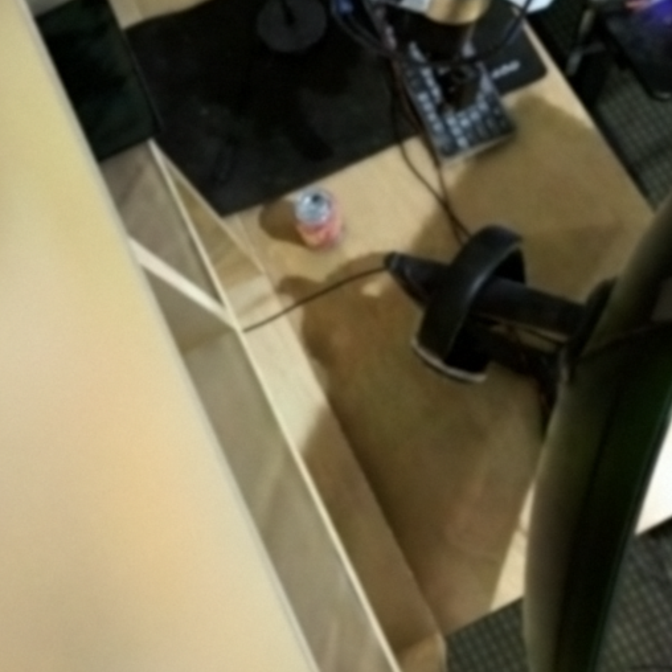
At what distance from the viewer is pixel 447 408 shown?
3.677ft

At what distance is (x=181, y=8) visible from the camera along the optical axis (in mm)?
1304

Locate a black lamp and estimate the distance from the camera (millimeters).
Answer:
(296, 19), 1243 millimeters

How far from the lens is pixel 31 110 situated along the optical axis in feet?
1.410

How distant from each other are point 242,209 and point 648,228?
2.158 ft

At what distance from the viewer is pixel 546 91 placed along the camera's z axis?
3.909ft

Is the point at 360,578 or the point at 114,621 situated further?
the point at 360,578

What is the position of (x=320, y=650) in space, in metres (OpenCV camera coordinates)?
(-0.012, 0.252, 0.619)

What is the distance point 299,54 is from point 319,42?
0.134 feet

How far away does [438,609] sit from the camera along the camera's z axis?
1.073 metres

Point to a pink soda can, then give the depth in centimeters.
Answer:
(322, 213), 107.9 centimeters

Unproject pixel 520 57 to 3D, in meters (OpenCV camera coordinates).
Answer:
(0.305, -0.460, 1.205)

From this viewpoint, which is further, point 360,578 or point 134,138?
point 360,578

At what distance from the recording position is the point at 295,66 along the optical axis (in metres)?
1.252

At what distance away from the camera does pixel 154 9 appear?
1.310m

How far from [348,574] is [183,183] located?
435mm

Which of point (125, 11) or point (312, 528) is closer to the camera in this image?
point (312, 528)

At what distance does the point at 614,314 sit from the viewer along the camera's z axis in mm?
688

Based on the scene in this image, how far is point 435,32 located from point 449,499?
650 mm
